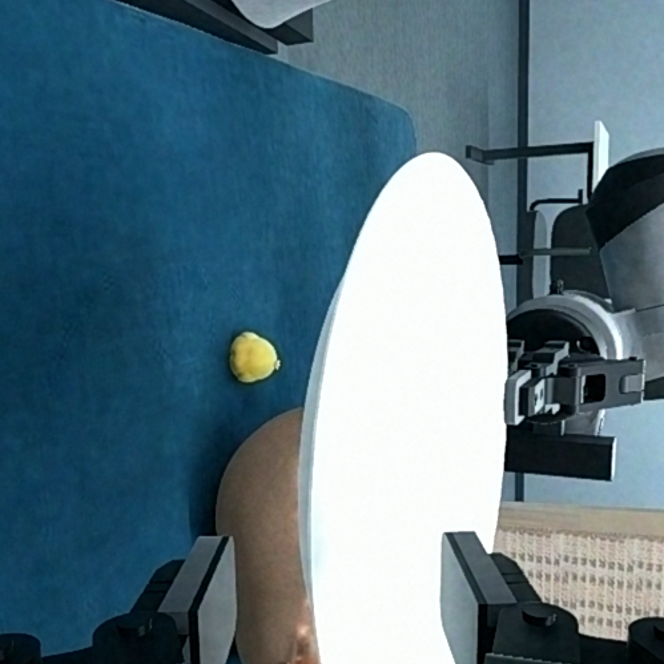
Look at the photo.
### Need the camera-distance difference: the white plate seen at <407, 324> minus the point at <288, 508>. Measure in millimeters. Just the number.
-184

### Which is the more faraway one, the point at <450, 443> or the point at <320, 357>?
point at <450, 443>

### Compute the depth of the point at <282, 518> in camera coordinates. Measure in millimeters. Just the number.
441

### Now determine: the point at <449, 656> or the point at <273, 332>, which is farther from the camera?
point at <273, 332>

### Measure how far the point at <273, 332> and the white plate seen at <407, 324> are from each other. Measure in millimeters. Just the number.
341

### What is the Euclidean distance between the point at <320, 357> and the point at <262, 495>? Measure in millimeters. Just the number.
279

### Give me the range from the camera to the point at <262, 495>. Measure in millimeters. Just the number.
447

